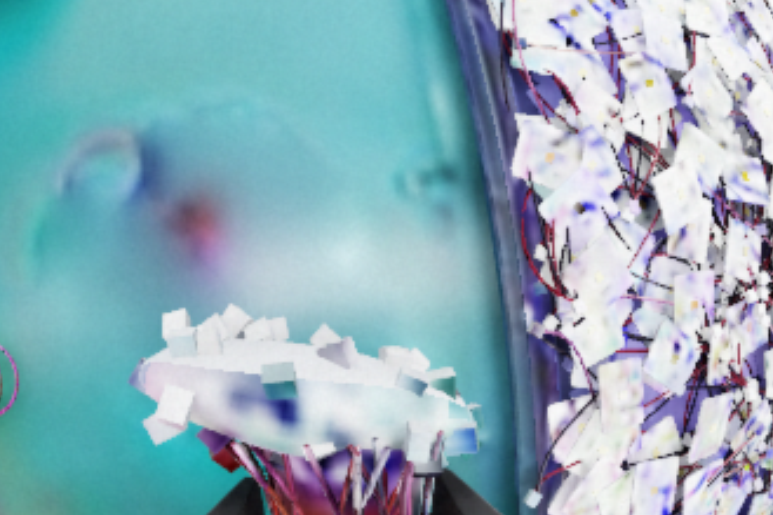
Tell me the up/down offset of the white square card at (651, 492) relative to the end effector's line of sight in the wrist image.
Down 4.3cm.
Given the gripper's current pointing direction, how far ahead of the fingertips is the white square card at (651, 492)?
Around 3.5cm.
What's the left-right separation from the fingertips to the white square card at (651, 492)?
Right 11.2cm.
